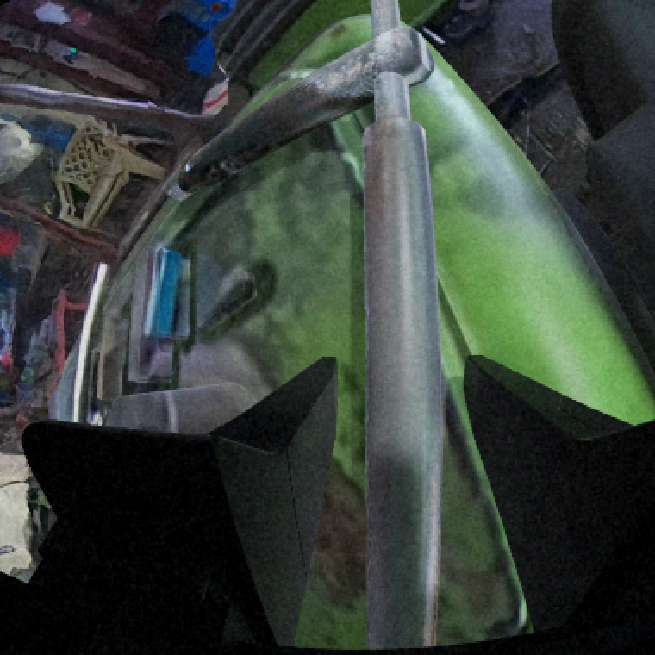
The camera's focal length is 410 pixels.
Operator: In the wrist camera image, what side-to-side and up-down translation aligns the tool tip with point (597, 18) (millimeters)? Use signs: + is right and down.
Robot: 113, -149
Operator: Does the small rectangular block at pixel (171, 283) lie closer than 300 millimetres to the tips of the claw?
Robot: yes
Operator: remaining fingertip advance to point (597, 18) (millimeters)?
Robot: 100
